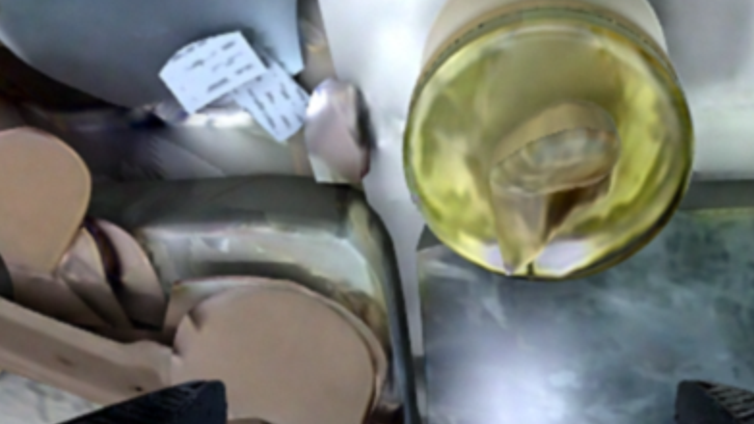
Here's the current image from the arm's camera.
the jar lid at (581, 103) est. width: 8.2 cm.
